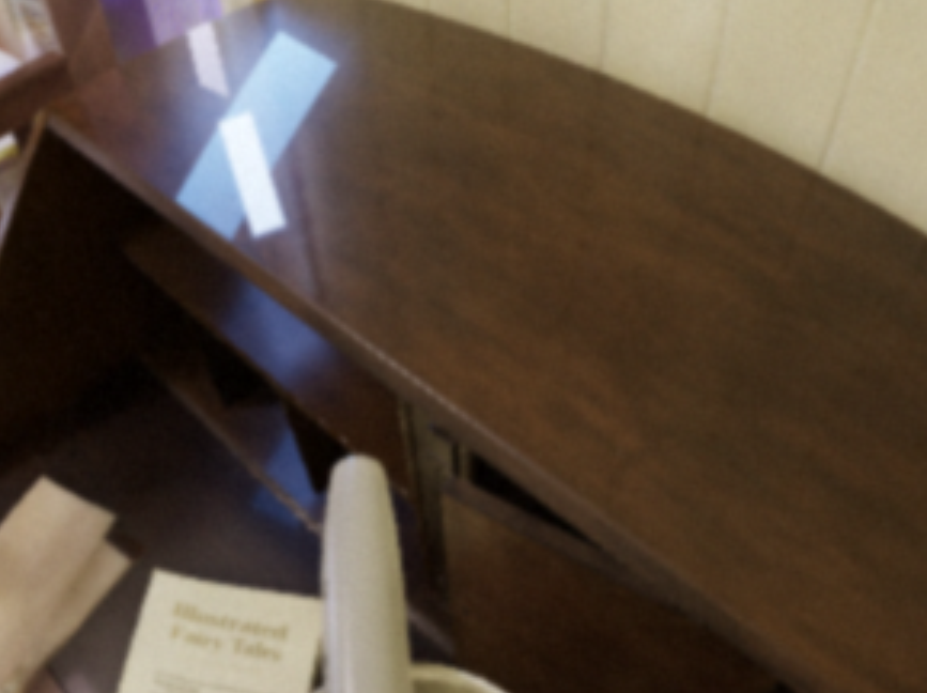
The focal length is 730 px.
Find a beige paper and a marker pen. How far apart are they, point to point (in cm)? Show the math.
Beige paper: at (11, 624), depth ≈ 47.3 cm
Marker pen: at (354, 559), depth ≈ 13.7 cm
Offset in the image plane ≈ 34.4 cm
Depth offset = 47.3 − 13.7 = 33.6 cm
Straight-line distance = √(offset in the image plane² + depth offset²) = √(34.4² + 33.6²) = 48.1 cm
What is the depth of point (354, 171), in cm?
37.1
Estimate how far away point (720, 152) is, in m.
0.380
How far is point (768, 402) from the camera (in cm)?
27.5
